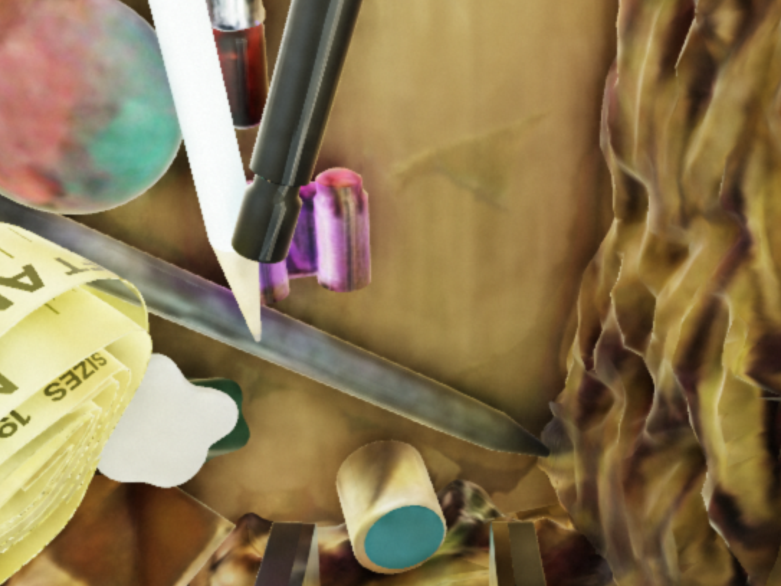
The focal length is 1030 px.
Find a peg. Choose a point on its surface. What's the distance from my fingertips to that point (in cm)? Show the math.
Where the fingertips would meet: at (404, 573), depth ≈ 17.3 cm
Peg: at (387, 527), depth ≈ 19.1 cm
Forward = object depth - fingertip depth = 19.1 - 17.3 = 1.8 cm
Right of the fingertips ≈ -0.4 cm
Down from the fingertips ≈ -0.3 cm
Distance = √(forward² + right² + down²) = √(1.8² + (-0.4)² + (-0.3)²) = 1.9 cm
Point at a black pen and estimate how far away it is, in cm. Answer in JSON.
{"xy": [261, 233], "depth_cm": 14.8}
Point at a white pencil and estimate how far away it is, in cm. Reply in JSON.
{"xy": [176, 23], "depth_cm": 13.8}
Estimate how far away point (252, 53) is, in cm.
14.9
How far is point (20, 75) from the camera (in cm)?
13.5
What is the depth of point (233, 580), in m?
0.197
